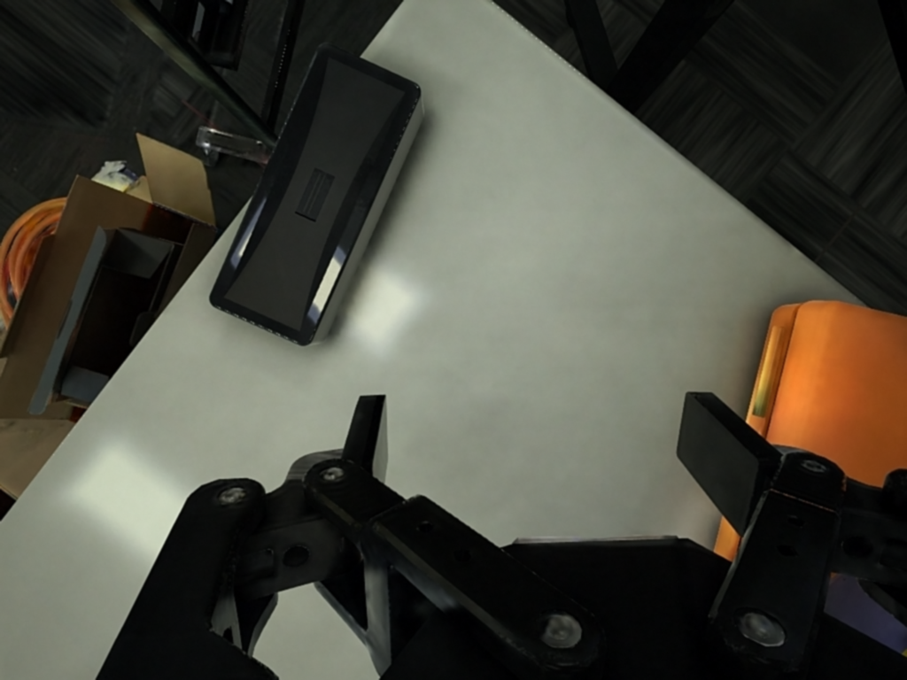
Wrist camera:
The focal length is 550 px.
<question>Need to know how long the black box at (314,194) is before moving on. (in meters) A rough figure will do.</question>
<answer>0.12 metres.</answer>
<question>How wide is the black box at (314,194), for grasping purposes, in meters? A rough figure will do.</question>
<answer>0.05 metres.</answer>
